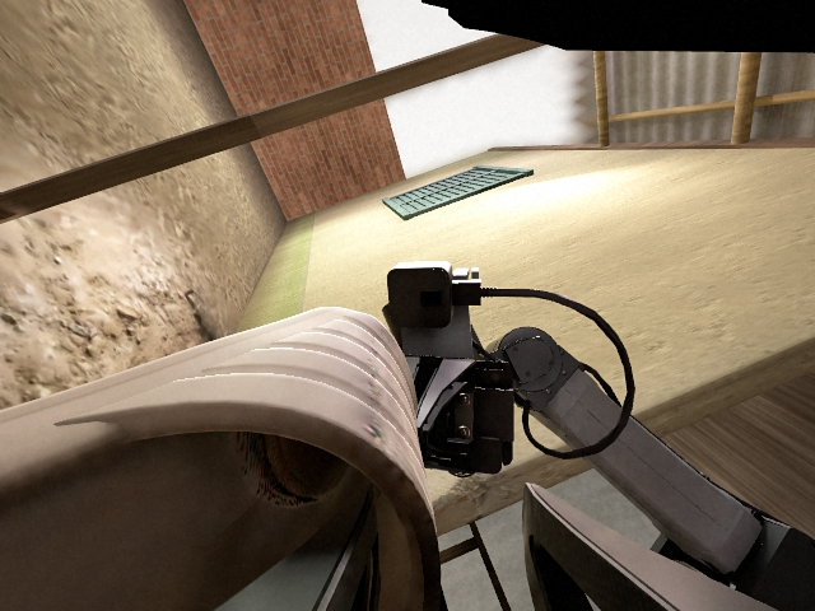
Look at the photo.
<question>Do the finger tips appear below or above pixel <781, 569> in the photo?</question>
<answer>above</answer>
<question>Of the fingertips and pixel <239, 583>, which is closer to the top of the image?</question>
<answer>the fingertips</answer>
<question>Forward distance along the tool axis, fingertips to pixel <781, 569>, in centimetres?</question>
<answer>12 centimetres</answer>
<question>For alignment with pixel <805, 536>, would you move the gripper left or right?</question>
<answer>right</answer>
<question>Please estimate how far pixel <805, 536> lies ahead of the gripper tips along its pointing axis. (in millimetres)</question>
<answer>142 millimetres</answer>
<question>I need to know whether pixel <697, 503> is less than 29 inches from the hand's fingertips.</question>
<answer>yep</answer>
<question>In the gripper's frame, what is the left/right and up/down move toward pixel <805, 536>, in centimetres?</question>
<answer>right by 29 centimetres, then down by 15 centimetres</answer>
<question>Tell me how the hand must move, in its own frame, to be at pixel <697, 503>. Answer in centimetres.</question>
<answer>right by 22 centimetres, then down by 13 centimetres, then forward by 16 centimetres</answer>
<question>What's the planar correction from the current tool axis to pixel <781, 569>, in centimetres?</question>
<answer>right by 26 centimetres, then down by 16 centimetres</answer>
